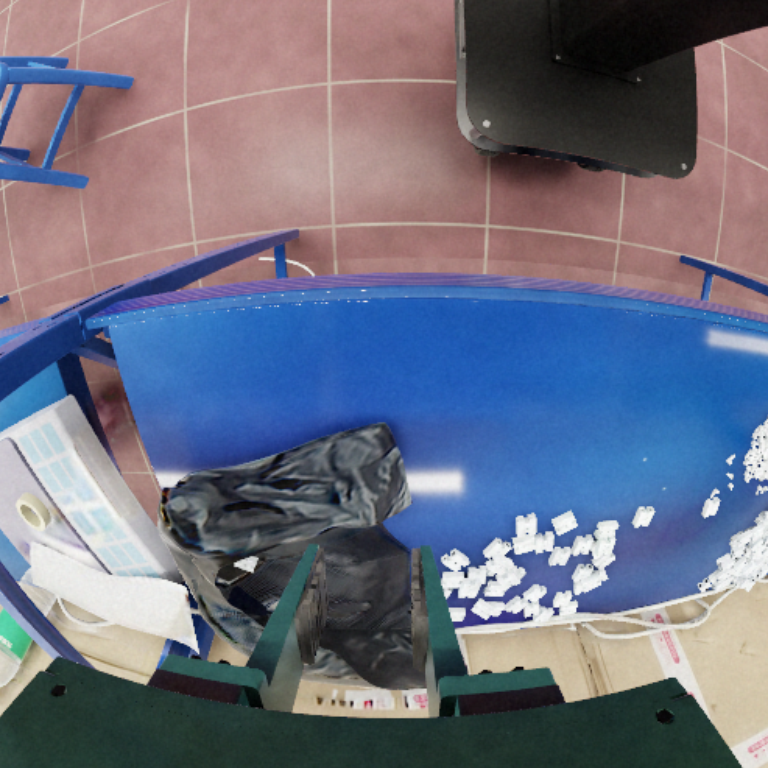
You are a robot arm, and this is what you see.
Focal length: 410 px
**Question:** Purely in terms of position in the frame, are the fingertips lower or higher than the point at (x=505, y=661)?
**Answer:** higher

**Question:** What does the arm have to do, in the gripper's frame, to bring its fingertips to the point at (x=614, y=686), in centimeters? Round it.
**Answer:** 28 cm to the right / 30 cm down / 16 cm forward

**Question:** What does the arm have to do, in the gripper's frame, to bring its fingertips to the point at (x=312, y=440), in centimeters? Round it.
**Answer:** 5 cm to the left / 2 cm up / 15 cm forward

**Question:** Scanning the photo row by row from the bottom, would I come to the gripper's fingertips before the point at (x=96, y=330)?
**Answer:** yes

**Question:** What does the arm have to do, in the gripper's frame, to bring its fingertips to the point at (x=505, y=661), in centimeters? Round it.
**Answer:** 14 cm to the right / 27 cm down / 21 cm forward

